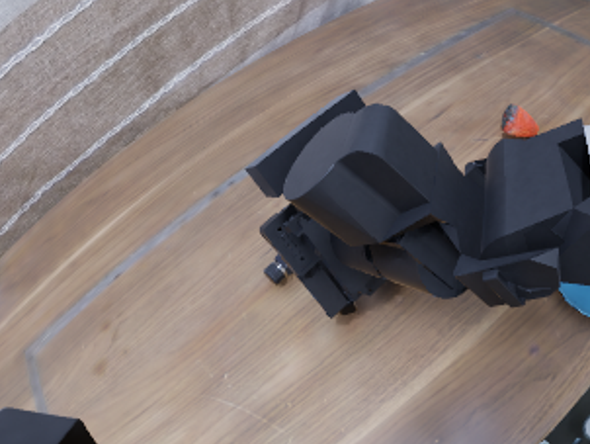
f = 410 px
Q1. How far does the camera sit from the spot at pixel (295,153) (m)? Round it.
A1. 0.26 m

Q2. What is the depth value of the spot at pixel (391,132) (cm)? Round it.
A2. 18 cm

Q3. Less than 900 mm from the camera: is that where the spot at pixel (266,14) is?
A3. yep

